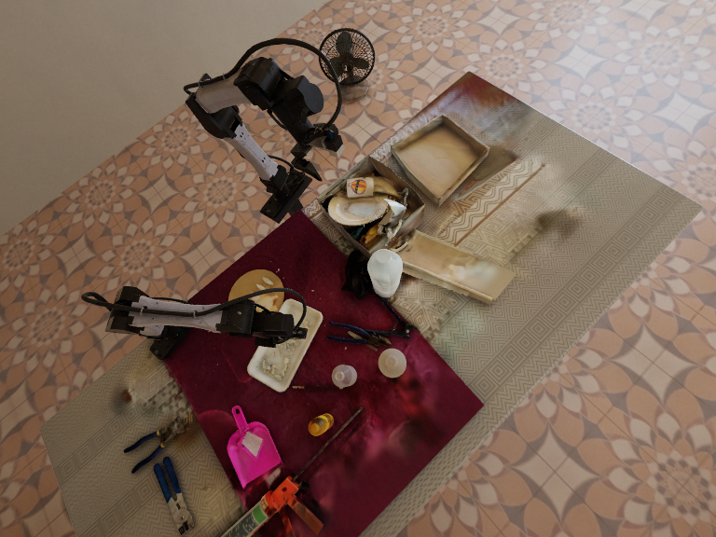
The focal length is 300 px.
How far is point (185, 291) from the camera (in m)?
2.005
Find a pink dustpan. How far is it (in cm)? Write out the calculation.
Location: (243, 471)
Endpoints: (233, 408), (262, 474)
Span in pixels = sqrt((262 - 233)**2 + (474 - 408)**2) = 72 px
Physical span ~ 20.5 cm
Depth = focal length * physical span / span in pixels = 300 * 20.5 / 72 = 85.4 cm
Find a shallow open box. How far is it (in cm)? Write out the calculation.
Location: (428, 163)
Endpoints: (411, 179), (463, 127)
Span in pixels = sqrt((463 - 411)**2 + (179 - 127)**2) = 74 px
Physical span ~ 28.3 cm
Depth = focal length * physical span / span in pixels = 300 * 28.3 / 74 = 114.7 cm
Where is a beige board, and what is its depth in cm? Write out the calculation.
Location: (471, 276)
Endpoints: (396, 245), (502, 291)
Span in pixels = sqrt((502 - 396)**2 + (291 - 245)**2) = 116 px
Physical span ~ 34.8 cm
Depth = focal length * physical span / span in pixels = 300 * 34.8 / 116 = 90.0 cm
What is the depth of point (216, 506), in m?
0.851
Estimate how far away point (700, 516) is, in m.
1.293
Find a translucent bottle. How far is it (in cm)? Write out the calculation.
Location: (384, 368)
Endpoints: (392, 348), (392, 377)
Span in pixels = 377 - 348 = 29 px
Physical span ~ 7.1 cm
Depth = focal length * physical span / span in pixels = 300 * 7.1 / 29 = 73.4 cm
